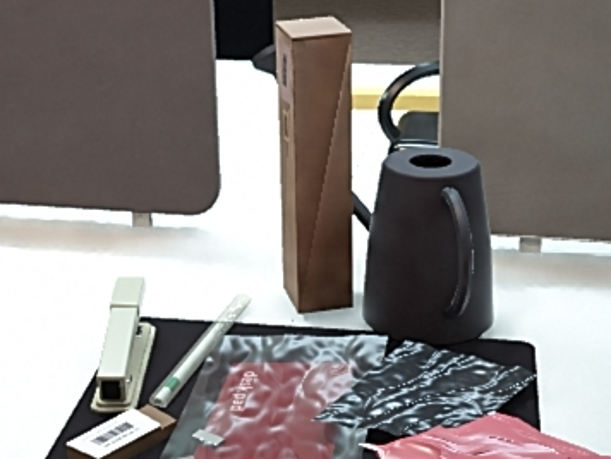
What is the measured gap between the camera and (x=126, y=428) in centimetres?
100.8

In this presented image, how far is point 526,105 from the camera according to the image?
50.97 inches

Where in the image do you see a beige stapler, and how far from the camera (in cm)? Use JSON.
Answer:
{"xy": [124, 391], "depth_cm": 105.8}

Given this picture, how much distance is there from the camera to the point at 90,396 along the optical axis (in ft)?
3.562

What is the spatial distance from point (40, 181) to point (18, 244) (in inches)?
3.47

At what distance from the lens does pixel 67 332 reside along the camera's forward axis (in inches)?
47.31

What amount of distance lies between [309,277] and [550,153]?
299 millimetres

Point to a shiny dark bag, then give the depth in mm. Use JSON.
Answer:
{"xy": [419, 384], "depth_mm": 1072}

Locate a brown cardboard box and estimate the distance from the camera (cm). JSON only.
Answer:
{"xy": [325, 47], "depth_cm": 112.8}

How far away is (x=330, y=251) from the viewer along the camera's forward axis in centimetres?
121.3

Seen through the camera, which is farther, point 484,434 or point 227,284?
point 227,284

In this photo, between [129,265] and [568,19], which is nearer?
[568,19]

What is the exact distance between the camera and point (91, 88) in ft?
4.523

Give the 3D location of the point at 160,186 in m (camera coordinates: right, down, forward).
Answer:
(-0.170, -0.050, 1.412)

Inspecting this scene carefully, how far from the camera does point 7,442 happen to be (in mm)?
1022

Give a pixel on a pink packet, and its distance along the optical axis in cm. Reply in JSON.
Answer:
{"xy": [452, 456], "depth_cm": 96.0}

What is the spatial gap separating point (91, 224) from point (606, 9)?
63.7 cm

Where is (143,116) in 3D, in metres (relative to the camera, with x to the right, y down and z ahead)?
(-0.187, -0.131, 1.380)

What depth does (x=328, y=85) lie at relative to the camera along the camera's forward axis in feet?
3.752

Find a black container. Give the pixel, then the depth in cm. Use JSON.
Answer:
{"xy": [443, 263], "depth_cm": 113.5}

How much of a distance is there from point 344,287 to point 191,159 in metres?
0.271
